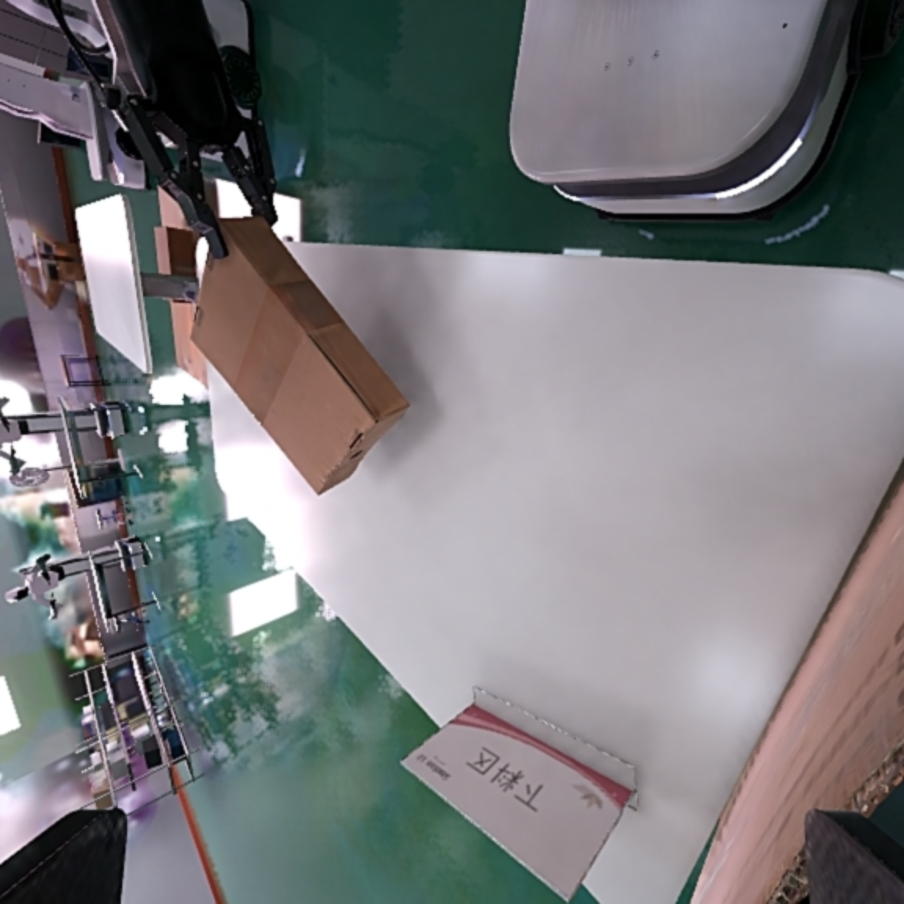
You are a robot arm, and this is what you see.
The off-center distance of the sign holder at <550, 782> from the gripper centerline is 7.0 cm to the right.
The off-center distance of the point at <681, 768> from the gripper centerline is 16.8 cm to the right.
The off-center distance of the point at <639, 380> from the gripper centerline is 12.3 cm to the right.
Looking down the gripper's axis, the fingertips are behind the sign holder by 34.8 cm.
